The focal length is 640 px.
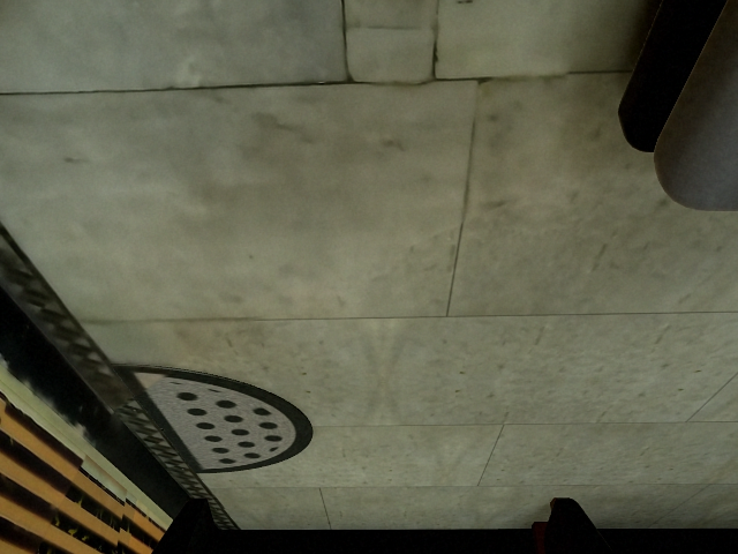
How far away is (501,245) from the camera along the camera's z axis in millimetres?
871

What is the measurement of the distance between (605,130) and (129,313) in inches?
29.65

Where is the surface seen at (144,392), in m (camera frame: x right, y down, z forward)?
(-0.446, 0.231, 1.265)

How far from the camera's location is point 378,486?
1.807 m

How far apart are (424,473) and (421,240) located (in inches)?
40.50

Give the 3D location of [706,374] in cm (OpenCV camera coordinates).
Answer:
(63.9, 18.5, 120.4)

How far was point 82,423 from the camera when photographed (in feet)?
3.976

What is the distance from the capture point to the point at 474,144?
0.716 meters

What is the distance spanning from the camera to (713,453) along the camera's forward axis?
157.0cm

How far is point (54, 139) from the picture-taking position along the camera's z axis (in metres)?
0.710

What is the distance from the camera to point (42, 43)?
608mm

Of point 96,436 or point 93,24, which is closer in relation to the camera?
point 93,24

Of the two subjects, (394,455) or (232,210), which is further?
(394,455)

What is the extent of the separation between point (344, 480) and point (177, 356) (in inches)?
31.41

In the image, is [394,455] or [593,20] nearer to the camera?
[593,20]

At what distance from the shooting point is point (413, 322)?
1044mm

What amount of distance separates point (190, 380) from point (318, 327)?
1.062 ft

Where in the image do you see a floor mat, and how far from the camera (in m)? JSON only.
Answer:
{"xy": [211, 413], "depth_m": 1.353}
